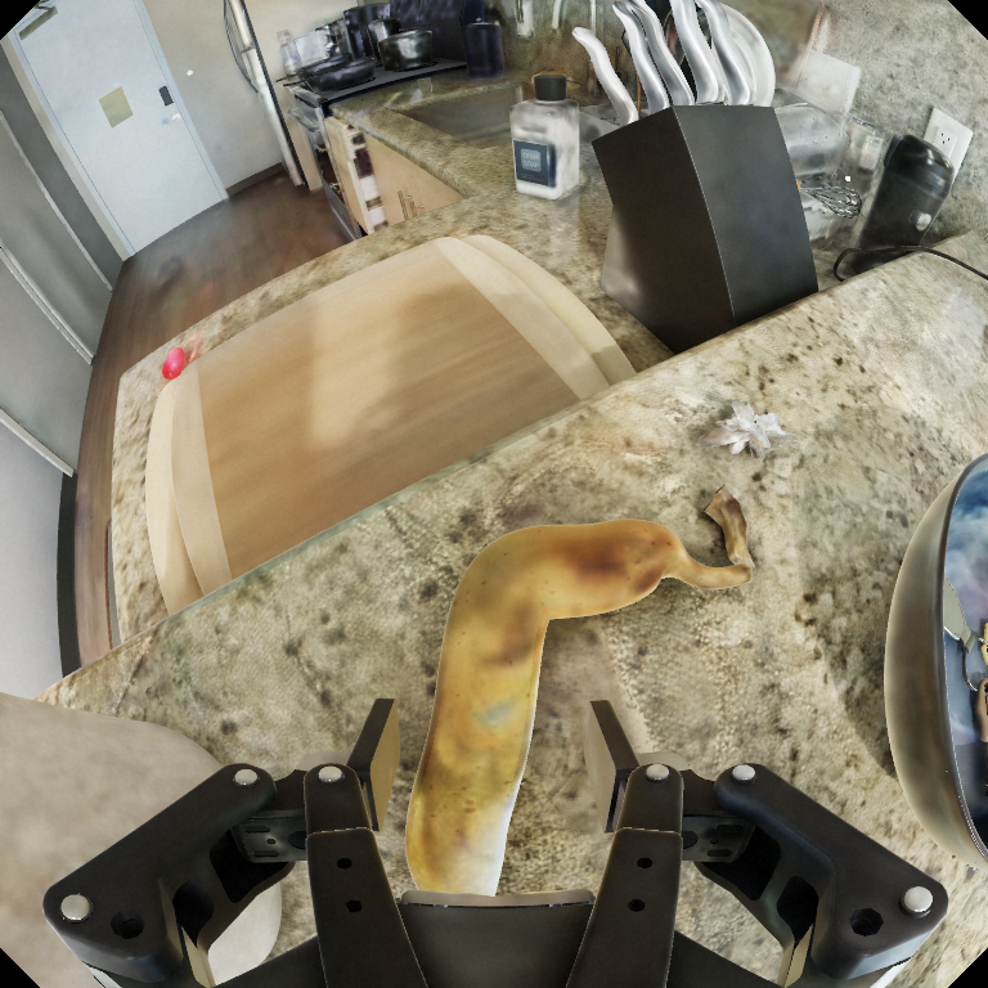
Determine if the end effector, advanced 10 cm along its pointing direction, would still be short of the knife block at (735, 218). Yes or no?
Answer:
yes
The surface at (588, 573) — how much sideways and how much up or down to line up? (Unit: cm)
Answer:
right by 3.2 cm, up by 4.2 cm
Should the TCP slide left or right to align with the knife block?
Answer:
right
